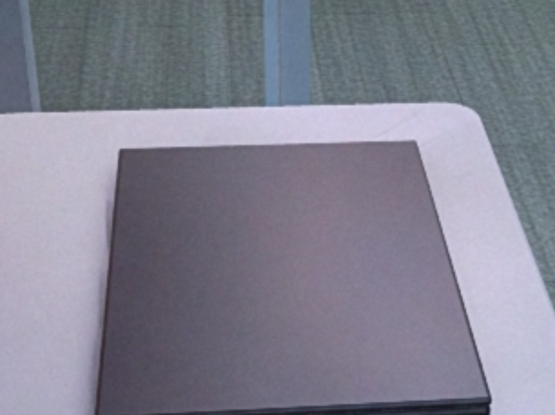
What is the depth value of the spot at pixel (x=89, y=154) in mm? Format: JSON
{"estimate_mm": 1069}
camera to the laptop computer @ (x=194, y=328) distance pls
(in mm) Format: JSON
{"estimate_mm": 839}
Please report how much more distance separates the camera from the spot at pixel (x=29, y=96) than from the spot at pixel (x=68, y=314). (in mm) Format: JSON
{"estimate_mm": 1595}
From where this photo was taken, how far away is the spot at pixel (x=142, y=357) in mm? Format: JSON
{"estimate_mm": 815}
